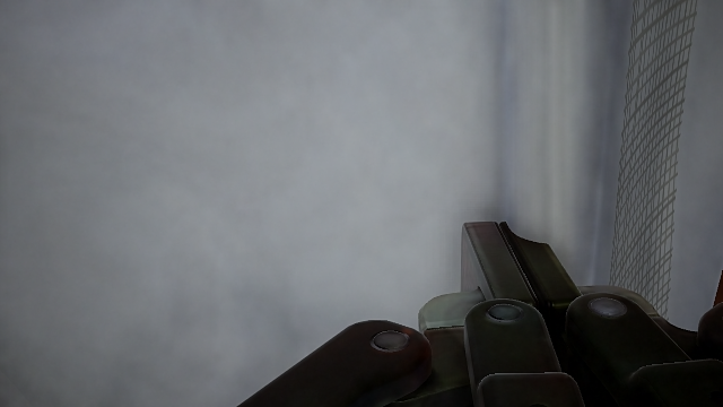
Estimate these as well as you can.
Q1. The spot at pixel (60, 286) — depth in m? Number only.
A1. 0.237

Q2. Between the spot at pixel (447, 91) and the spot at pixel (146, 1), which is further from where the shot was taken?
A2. spot at pixel (146, 1)

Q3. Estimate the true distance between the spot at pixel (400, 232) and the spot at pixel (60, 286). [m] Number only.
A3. 0.110

